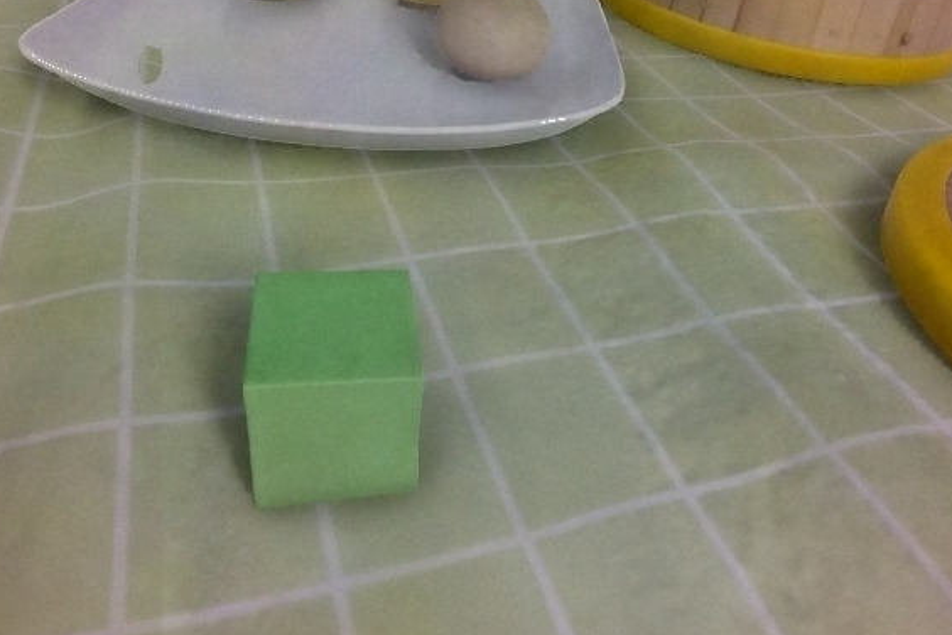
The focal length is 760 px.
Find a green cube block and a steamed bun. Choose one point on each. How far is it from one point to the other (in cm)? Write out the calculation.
Green cube block: at (304, 341), depth: about 15.0 cm
Steamed bun: at (492, 9), depth: about 31.2 cm
Gap in the image plane: about 11.5 cm
Depth gap = 31.2 - 15.0 = 16.2 cm
Distance = sqrt(gap in the image plane^2 + depth gap^2) = sqrt(11.5^2 + 16.2^2) = 19.9 cm
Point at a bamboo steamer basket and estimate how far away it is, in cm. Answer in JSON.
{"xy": [731, 0], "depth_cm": 38.4}
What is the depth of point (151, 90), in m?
0.29
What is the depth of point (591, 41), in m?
0.37
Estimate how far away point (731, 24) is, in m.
0.39
